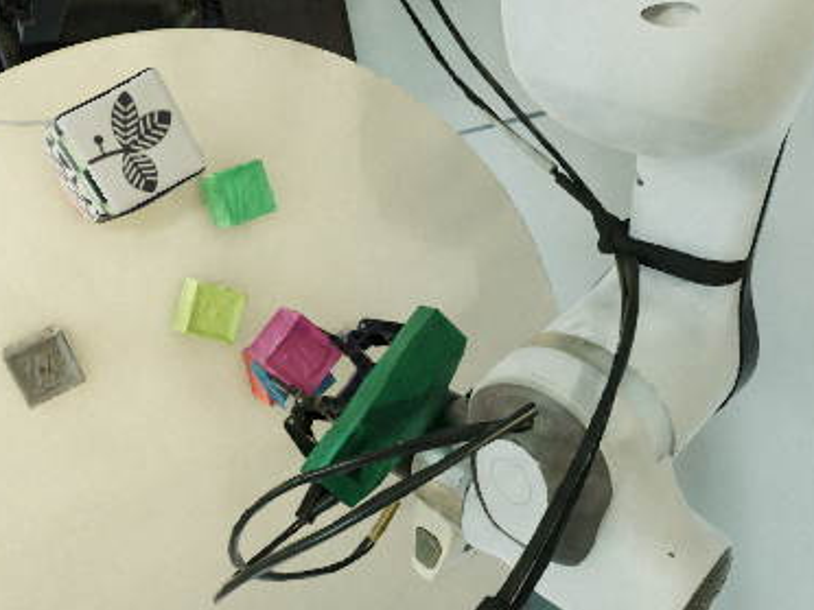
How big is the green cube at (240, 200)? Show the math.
Actual size ≈ 5.4 cm
Edges: (229, 168), (247, 220)
Apparent size = √((247 - 229)² + (220 - 168)²) = 55 px
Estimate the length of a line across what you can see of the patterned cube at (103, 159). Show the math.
Actual size ≈ 8.1 cm
Edges: (84, 100), (122, 216)
Apparent size = √((122 - 84)² + (216 - 100)²) = 122 px
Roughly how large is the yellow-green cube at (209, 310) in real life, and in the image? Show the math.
Actual size ≈ 5.4 cm
Edges: (202, 338), (216, 286)
Apparent size = √((216 - 202)² + (338 - 286)²) = 54 px
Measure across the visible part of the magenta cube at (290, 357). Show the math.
Actual size ≈ 5.4 cm
Edges: (276, 375), (315, 326)
Apparent size = √((315 - 276)² + (375 - 326)²) = 63 px
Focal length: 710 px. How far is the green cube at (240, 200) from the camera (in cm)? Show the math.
Depth = focal length × actual size / apparent size = 710 × 5.4 / 55 = 69.7 cm
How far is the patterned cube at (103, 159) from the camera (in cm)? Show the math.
Depth = focal length × actual size / apparent size = 710 × 8.1 / 122 = 47.1 cm
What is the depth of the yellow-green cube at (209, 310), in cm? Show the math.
Depth = focal length × actual size / apparent size = 710 × 5.4 / 54 = 71.0 cm
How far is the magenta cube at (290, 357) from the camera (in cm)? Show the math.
Depth = focal length × actual size / apparent size = 710 × 5.4 / 63 = 60.9 cm
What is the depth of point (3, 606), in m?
0.69
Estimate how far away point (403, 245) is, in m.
0.85
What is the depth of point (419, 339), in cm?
45.0
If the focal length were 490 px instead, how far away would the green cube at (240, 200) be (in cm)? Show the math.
Depth = focal length × actual size / apparent size = 490 × 5.4 / 55 = 48.1 cm
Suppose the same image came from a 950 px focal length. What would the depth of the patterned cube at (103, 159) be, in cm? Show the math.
Depth = focal length × actual size / apparent size = 950 × 8.1 / 122 = 63.1 cm
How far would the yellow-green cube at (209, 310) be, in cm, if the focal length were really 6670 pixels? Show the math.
Depth = focal length × actual size / apparent size = 6670 × 5.4 / 54 = 667.0 cm
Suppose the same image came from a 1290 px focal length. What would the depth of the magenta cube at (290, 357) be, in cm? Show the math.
Depth = focal length × actual size / apparent size = 1290 × 5.4 / 63 = 110.6 cm
